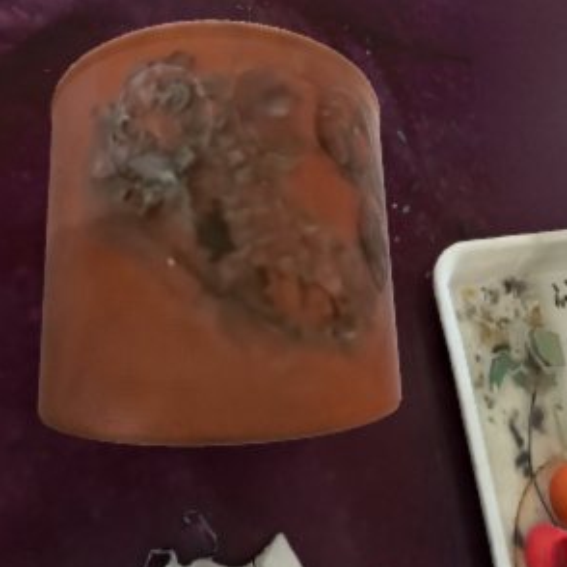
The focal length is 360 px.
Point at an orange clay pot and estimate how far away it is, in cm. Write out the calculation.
Pixel: (272, 290)
Edges: (219, 21), (219, 445)
Apparent size = 445 - 21 = 424 px
Physical size ~ 9.4 cm
Depth = focal length * physical size / apparent size = 360 * 9.4 / 424 = 8.0 cm
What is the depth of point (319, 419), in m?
0.077
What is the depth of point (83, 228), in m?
0.087
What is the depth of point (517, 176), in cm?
26.1
